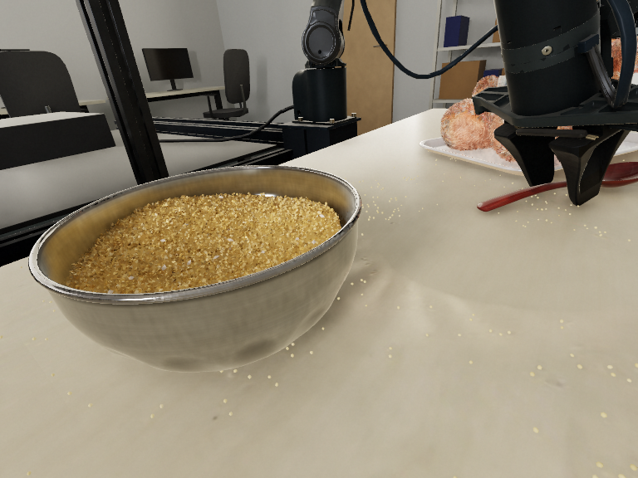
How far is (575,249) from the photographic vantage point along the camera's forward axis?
222 mm

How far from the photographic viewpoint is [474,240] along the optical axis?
0.242 meters

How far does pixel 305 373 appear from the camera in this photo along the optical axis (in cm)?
14.7

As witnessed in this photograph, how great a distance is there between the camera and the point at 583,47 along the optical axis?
8.22 inches

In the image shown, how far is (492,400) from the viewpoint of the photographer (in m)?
0.129

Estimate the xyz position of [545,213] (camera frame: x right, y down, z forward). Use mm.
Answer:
(190, -21, 273)

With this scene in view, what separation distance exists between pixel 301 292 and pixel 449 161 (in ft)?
1.261

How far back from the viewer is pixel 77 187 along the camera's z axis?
1.488ft

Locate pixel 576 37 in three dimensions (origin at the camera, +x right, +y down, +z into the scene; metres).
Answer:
(0.165, -0.129, 0.209)

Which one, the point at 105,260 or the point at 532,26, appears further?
the point at 532,26

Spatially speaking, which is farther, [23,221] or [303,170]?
[23,221]

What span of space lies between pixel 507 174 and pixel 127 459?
40.6 cm

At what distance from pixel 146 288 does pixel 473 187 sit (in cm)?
31.7

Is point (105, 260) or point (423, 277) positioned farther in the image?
point (423, 277)

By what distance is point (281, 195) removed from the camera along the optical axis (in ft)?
0.700

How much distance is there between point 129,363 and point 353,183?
0.928ft

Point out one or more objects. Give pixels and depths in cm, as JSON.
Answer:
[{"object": "dark red spoon", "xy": [487, 204], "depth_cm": 28.5}]

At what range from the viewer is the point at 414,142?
1.784 feet
